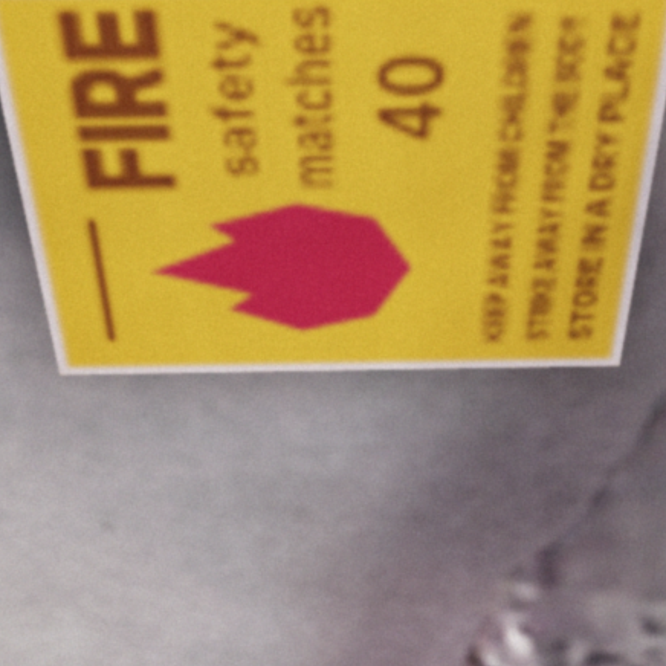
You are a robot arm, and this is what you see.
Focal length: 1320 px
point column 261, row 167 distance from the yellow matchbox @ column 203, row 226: 0.7 centimetres
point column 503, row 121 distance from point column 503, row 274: 1.4 centimetres
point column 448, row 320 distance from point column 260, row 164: 2.2 centimetres
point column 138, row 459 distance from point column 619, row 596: 6.2 centimetres
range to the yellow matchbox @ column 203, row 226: 10.3 centimetres
